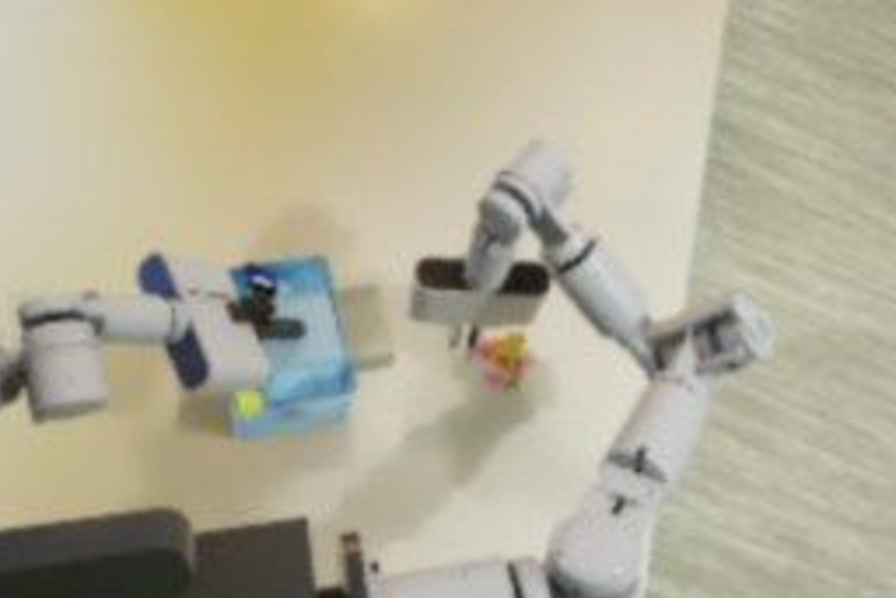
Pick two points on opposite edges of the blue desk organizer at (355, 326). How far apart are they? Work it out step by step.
Real span ≈ 21.7 cm
Edges: (288, 259), (321, 426)
Span in pixels = √((321 - 288)² + (426 - 259)²) = 170 px
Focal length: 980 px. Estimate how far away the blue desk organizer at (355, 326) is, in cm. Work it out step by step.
Depth = focal length · real span / span in pixels = 980 · 21.7 / 170 = 125.1 cm
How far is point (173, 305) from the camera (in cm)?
101.3
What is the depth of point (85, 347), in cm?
89.3
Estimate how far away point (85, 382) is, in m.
0.880
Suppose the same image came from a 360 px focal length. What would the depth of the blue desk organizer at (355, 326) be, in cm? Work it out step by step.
Depth = focal length · real span / span in pixels = 360 · 21.7 / 170 = 46.0 cm
